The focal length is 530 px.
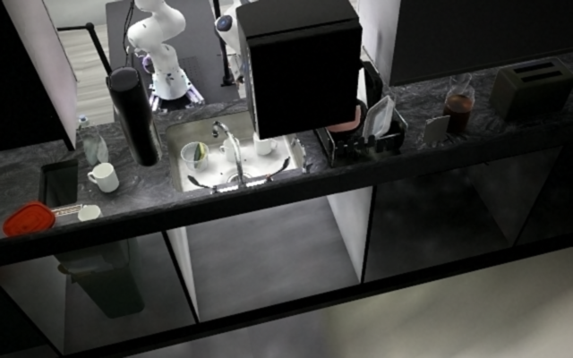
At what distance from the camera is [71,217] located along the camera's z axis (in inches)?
76.97

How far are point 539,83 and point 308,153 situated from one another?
944mm

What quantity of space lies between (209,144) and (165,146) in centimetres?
24.6

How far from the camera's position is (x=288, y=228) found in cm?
281.0

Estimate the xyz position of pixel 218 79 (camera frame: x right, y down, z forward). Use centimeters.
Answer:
(-33.8, -49.9, 265.1)

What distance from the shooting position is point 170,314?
2.513 meters

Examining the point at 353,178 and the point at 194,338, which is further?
the point at 194,338

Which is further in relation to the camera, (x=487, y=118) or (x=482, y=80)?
(x=482, y=80)

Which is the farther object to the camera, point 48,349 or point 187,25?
point 187,25

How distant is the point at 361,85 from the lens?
208.6 cm

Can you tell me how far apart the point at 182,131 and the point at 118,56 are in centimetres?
79.6

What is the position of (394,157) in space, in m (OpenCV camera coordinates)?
(0.397, -0.077, 1.953)

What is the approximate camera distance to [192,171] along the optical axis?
2.277m

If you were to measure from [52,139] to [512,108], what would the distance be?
1702mm

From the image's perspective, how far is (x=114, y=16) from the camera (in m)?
3.061

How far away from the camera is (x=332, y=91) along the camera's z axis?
1623 mm

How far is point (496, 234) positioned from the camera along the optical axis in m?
2.735
